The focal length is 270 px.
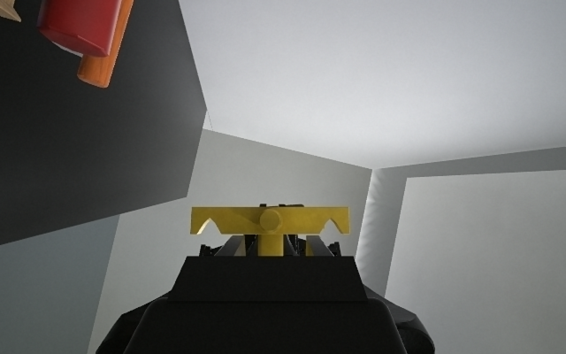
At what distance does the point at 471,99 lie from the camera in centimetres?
121.6

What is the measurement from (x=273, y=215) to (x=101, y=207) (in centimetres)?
72.7

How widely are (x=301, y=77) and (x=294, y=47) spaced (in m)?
0.257

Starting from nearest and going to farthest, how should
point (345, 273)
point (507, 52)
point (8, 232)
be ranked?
point (345, 273)
point (8, 232)
point (507, 52)

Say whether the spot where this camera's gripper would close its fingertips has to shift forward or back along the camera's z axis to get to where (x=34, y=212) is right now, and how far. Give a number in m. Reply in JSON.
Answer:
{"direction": "forward", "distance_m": 0.315}

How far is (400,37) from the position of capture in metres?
0.905

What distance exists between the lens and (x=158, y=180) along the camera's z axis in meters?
1.219

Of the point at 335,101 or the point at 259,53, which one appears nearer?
the point at 259,53

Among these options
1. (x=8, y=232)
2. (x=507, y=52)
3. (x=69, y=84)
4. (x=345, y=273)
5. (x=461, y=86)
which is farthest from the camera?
(x=461, y=86)

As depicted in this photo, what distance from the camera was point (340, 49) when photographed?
1.038 m

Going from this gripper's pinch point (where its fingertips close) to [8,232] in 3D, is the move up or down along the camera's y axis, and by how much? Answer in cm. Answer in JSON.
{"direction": "down", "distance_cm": 4.4}

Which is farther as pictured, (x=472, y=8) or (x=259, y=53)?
(x=259, y=53)

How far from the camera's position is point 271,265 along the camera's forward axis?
76 millimetres

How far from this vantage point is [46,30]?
0.064 meters

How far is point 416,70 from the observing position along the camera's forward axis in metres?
1.077

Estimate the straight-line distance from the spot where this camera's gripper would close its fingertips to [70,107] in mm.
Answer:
537

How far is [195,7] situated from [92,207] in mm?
754

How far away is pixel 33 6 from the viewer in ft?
1.194

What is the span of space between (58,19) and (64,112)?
1.738 ft

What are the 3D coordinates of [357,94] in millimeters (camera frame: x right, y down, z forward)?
(381, -422, 1401)

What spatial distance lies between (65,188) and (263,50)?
91.2cm

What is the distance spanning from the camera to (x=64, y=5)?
64mm

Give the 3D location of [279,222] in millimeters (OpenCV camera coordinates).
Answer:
(-2, 23, 139)

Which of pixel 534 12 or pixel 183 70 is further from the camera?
pixel 183 70

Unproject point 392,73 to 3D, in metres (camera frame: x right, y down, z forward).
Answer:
(0.453, -0.427, 1.139)

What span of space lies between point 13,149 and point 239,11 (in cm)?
79.8

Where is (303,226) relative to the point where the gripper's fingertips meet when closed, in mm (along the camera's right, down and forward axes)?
(16, -9, 24)
